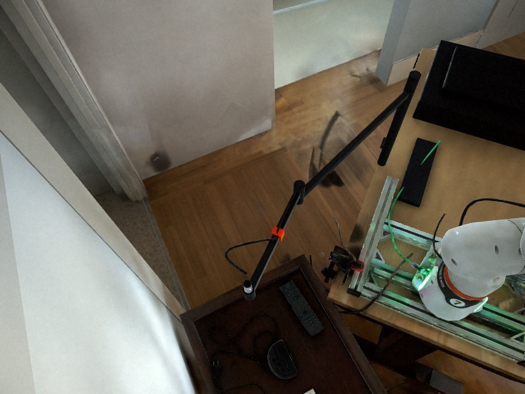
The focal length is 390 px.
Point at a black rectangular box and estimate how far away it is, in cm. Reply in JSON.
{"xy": [481, 77], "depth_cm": 138.8}
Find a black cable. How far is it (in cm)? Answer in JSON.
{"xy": [214, 367], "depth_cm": 108.2}
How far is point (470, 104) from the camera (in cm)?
135.8
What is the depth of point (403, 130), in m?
1.423
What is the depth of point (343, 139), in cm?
232.6
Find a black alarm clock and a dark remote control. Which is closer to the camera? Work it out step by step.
Black alarm clock: pixel (276, 360), depth ≈ 106.4 cm
Dark remote control: pixel (291, 288), depth ≈ 118.7 cm
Compare the depths: 106.4 < 118.7
Answer: black alarm clock
